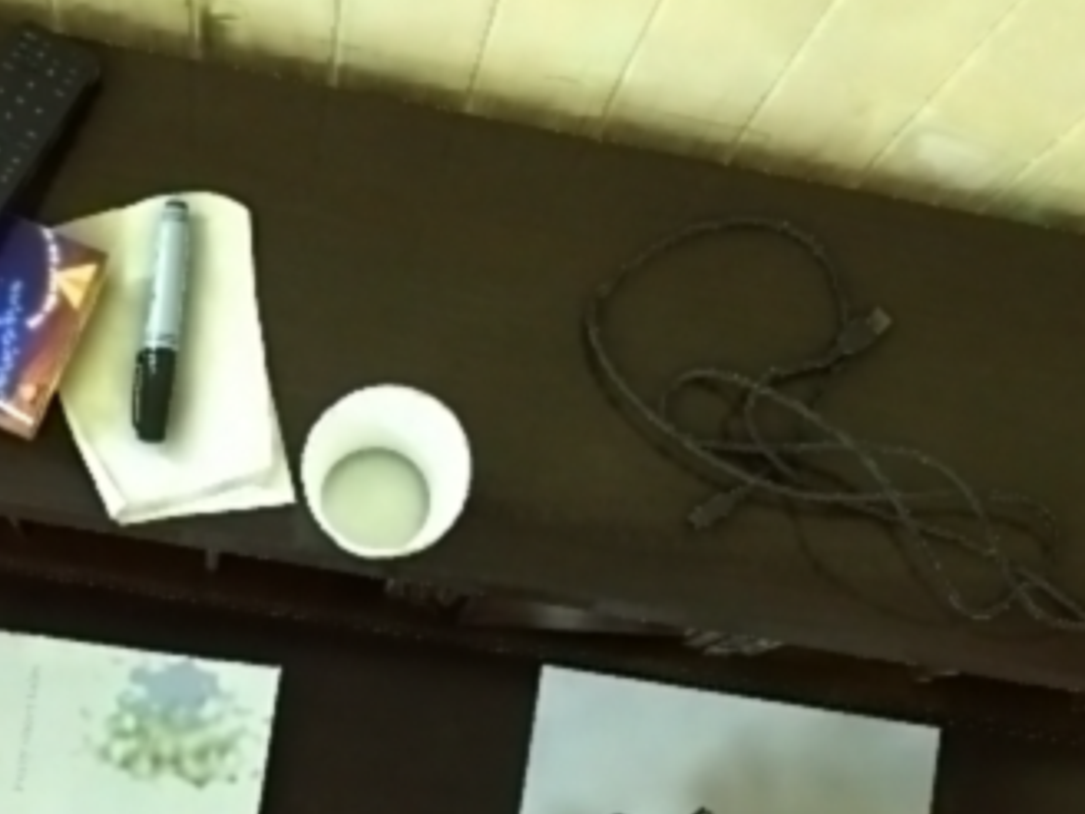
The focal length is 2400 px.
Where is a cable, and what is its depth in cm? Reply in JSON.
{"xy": [868, 332], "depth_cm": 141.0}
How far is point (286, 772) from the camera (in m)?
1.575
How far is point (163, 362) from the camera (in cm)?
132.1
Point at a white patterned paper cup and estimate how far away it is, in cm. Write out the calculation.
Position in the image: (418, 471)
Edges: (305, 471), (469, 471)
Size in pixels = 469 - 305 = 164 px
Real size ≈ 8.9 cm
Distance from the camera = focal length × real size / size in pixels = 2400 × 8.9 / 164 = 130.2 cm
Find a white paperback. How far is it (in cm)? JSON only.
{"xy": [147, 782], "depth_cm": 153.2}
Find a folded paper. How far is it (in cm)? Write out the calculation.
Position in the image: (216, 405)
Edges: (137, 205), (187, 512)
Size in pixels = √((187 - 137)² + (512 - 205)²) = 311 px
Real size ≈ 17.6 cm
Distance from the camera = focal length × real size / size in pixels = 2400 × 17.6 / 311 = 135.8 cm
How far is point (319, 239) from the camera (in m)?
1.368
